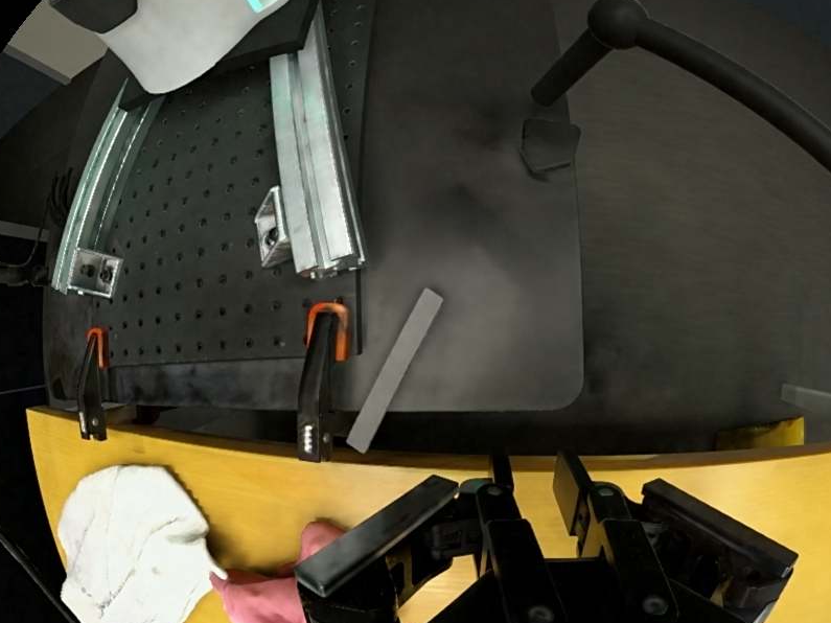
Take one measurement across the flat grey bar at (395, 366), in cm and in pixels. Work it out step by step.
Physical span ≈ 12.3 cm
Opposite edges: (354, 447), (434, 292)
Apparent span = √((434 - 354)² + (447 - 292)²) = 174 px
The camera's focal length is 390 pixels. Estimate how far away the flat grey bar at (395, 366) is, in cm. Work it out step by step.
Distance = focal length · physical span / apparent span = 390 · 12.3 / 174 = 27.6 cm
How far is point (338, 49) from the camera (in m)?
0.237
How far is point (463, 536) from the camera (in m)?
0.116
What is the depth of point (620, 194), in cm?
95.7
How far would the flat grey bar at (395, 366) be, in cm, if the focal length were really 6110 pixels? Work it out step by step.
Distance = focal length · physical span / apparent span = 6110 · 12.3 / 174 = 431.9 cm
